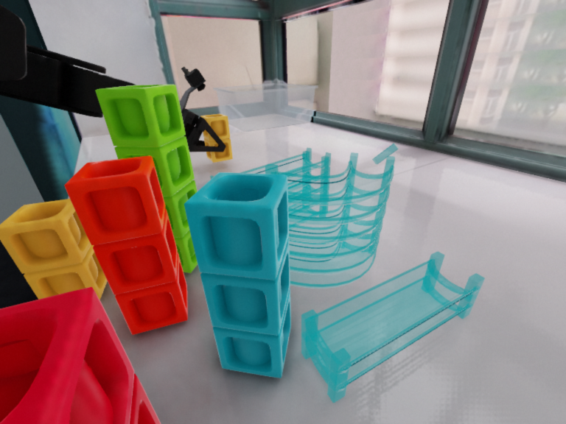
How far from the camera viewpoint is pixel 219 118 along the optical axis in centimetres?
53.3

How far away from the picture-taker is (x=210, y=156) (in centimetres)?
58.0

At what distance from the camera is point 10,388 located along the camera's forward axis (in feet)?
0.25

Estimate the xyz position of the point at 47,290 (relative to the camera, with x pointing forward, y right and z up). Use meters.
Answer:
(0.239, -0.209, -0.070)

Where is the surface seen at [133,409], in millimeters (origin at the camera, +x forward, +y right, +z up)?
(93, -51, -68)

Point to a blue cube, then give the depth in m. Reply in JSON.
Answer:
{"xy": [235, 312], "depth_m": 0.166}

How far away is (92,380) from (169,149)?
19.1 cm

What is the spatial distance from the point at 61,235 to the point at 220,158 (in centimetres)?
37.6

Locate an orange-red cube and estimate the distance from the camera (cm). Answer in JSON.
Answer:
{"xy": [147, 317], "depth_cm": 22.1}

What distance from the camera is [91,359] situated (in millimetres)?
85

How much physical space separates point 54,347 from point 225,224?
0.08 m

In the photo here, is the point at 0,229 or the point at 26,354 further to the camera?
the point at 0,229

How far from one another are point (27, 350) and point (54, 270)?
0.20 metres

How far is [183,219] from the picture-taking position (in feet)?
0.89

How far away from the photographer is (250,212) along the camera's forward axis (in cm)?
12.4

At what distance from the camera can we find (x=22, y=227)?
206 millimetres

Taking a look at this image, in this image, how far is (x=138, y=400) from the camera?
98 millimetres

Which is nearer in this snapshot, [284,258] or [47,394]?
[47,394]

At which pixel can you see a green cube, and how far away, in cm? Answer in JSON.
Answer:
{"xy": [135, 125], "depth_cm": 21.8}

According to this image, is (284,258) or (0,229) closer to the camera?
(284,258)
